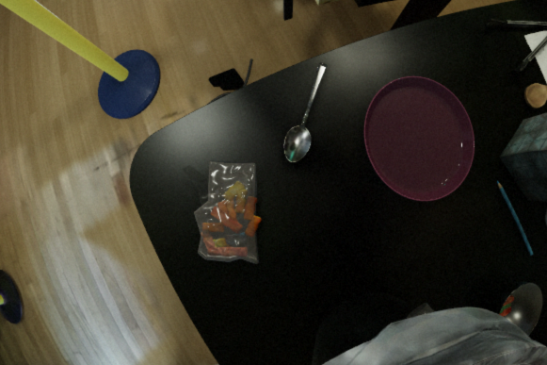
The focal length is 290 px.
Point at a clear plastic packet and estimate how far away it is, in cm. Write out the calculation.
Location: (219, 218)
Edge pixels: (218, 161), (228, 262)
Apparent size = √((228 − 218)² + (262 − 161)²) = 101 px
True size ≈ 14.0 cm
Depth = focal length × true size ÷ apparent size = 290 × 14.0 ÷ 101 = 40.2 cm
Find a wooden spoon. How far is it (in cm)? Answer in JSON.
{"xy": [536, 100], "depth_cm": 41.1}
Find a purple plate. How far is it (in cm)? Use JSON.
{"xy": [409, 144], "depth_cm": 40.8}
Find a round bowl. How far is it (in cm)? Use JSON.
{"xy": [529, 311], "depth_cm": 37.7}
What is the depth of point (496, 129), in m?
0.417
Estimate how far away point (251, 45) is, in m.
1.147
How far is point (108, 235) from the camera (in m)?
1.123
